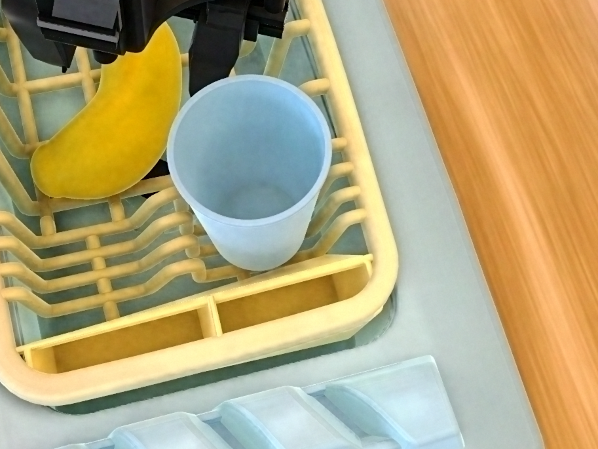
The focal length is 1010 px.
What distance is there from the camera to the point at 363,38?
0.360m

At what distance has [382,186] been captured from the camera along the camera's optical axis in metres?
0.338

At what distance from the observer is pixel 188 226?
1.110ft

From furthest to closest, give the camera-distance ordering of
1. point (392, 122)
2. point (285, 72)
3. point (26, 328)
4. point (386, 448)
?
point (285, 72)
point (392, 122)
point (26, 328)
point (386, 448)

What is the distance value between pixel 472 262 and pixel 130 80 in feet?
0.443

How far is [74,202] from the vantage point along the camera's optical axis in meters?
0.371

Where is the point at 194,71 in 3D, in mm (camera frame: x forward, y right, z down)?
(325, -34, -49)

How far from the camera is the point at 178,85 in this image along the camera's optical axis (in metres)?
0.371

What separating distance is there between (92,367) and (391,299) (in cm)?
9.8

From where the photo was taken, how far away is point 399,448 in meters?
0.294

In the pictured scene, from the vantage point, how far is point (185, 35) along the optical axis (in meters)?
0.413

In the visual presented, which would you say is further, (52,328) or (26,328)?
(52,328)

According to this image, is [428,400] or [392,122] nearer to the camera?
[428,400]

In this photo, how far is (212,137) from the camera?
31.9cm

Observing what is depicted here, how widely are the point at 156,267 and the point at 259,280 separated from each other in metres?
0.069

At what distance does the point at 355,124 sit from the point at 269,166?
3.3 centimetres

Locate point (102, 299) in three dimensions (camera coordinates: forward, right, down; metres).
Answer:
(0.342, -0.067, 0.025)
